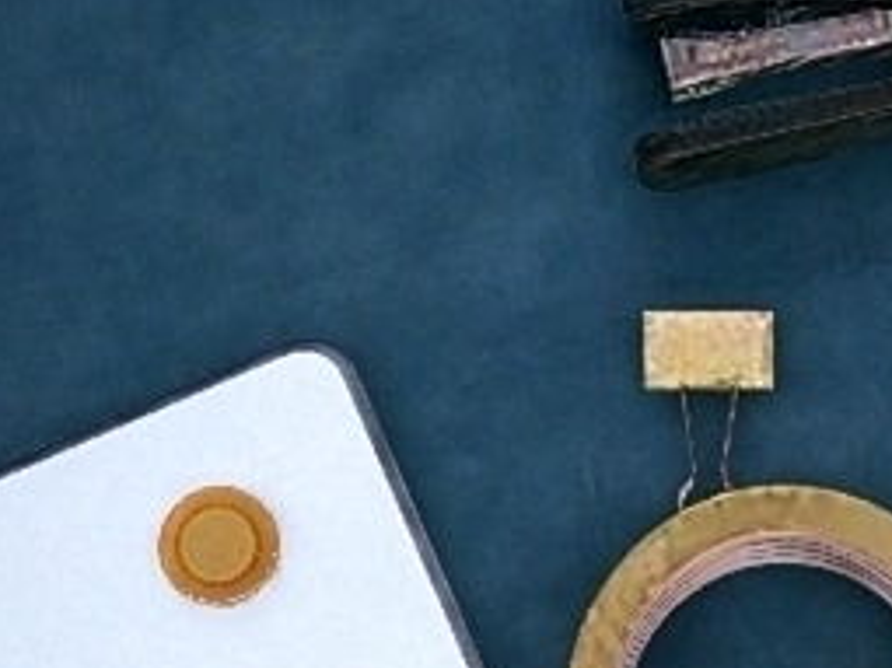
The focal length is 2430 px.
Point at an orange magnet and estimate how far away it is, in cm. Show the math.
Position in the image: (229, 533)
Opposite edges: (158, 545), (278, 545)
Span in the image = 278 - 158 = 120 px
Actual span ≈ 3.0 cm
Depth = focal length × actual span / span in the image = 2430 × 3.0 / 120 = 60.8 cm
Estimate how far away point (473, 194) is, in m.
0.621
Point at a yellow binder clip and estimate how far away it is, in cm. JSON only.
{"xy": [687, 344], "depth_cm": 60.4}
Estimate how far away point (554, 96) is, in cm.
62.5
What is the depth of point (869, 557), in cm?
55.6
